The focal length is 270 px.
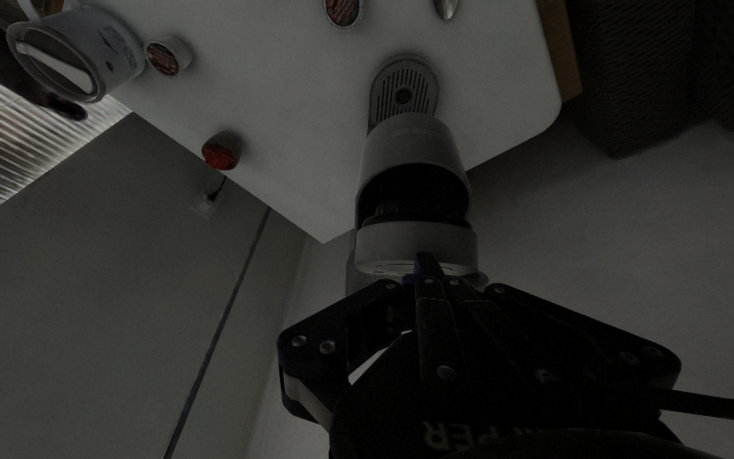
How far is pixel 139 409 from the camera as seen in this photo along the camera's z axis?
24.36 inches

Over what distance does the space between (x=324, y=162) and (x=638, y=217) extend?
1.995ft

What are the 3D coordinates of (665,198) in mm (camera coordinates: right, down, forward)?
(547, -57, 487)

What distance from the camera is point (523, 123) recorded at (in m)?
0.463

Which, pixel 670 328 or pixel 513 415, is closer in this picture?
pixel 513 415

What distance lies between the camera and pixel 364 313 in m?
0.101

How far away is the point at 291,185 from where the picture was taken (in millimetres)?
597

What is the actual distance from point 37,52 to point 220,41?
20.8 centimetres

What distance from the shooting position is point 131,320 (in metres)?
0.667

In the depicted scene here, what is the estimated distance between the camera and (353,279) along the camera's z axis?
19.3 cm

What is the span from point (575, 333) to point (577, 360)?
0.020 m

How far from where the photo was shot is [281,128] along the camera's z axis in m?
0.496

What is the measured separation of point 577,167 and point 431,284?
27.90 inches

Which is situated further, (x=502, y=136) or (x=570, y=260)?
(x=570, y=260)

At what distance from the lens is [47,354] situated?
546 mm

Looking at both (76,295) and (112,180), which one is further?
(112,180)

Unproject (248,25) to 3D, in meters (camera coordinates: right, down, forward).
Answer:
(-0.170, -0.291, 0.379)

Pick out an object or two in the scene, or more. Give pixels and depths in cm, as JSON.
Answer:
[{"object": "red-topped cup", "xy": [226, 141], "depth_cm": 47.6}, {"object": "white mug", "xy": [77, 23], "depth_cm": 33.6}, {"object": "white coffee pod", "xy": [167, 63], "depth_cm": 38.0}]
